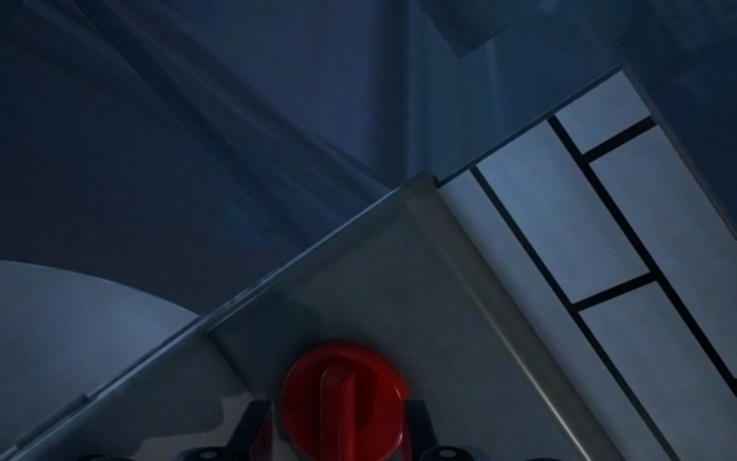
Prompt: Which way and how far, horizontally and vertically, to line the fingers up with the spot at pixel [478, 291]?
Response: 1.7 in right / 1.5 in up

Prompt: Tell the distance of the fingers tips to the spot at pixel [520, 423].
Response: roughly 2.4 in

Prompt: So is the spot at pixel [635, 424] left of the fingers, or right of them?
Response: right

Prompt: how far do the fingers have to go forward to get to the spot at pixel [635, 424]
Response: roughly 0.8 in

